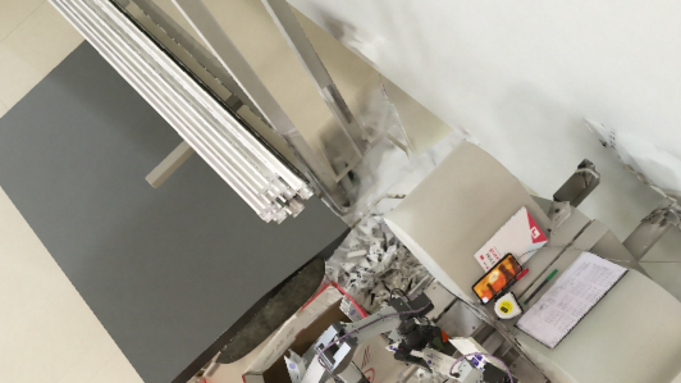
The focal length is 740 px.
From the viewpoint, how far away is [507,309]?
2143mm

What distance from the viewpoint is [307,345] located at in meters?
3.27

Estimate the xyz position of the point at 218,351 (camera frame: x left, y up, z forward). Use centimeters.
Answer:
(59.4, -77.9, 361.3)

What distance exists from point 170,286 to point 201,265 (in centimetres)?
18.5

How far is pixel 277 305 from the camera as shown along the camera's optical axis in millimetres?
3505

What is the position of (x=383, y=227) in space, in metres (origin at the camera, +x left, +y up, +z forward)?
(-0.203, -0.171, 3.508)

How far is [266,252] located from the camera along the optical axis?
363.3 centimetres

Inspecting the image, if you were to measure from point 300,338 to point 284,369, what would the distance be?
176 millimetres

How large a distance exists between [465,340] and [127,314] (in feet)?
6.97

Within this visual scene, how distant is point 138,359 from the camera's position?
3611mm

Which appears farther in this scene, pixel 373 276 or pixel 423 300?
pixel 373 276

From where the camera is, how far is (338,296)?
3083mm

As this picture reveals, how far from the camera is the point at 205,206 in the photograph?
385.4cm

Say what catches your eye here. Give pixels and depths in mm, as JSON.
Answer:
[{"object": "spiral notebook", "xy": [580, 299], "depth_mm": 2018}, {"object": "booklet", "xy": [525, 240], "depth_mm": 2199}]

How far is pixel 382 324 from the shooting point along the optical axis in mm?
2084

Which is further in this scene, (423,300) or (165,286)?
(165,286)

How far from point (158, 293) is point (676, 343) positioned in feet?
8.43

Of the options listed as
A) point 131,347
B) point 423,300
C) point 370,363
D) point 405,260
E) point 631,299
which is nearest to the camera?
point 631,299
